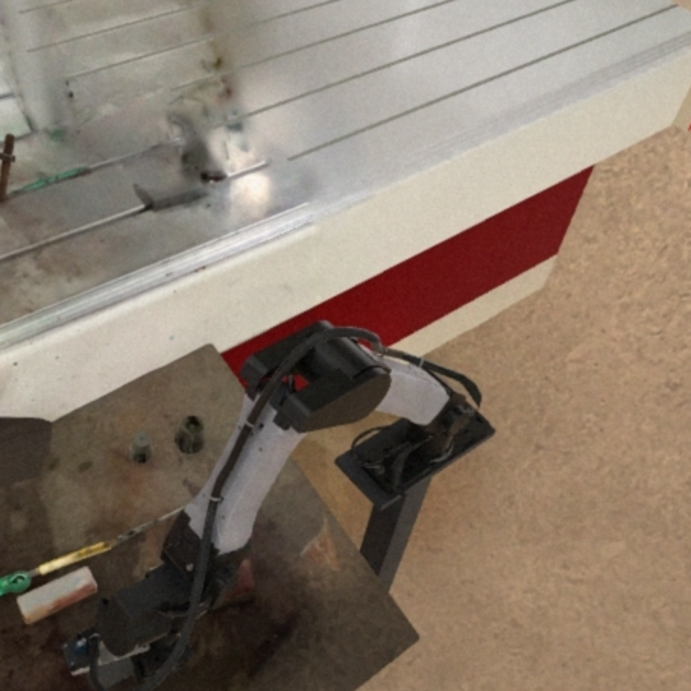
Query: How far does the whitish rectangular block at pixel (70, 593) lie from the point of view of this shot? Spell it out.
Result: one hundred seven centimetres
Query: Out of the spot at pixel (148, 79) and the dark grey curved strip at pixel (28, 448), which one is the farther away?
Result: the spot at pixel (148, 79)
Query: Next, the distance between the whitish rectangular block at pixel (70, 593) and the spot at pixel (596, 78). Spell it out.
Result: one hundred thirty-three centimetres
Query: What distance is the spot at pixel (398, 170) from the camera at? Spell it out.
Result: one hundred forty-two centimetres
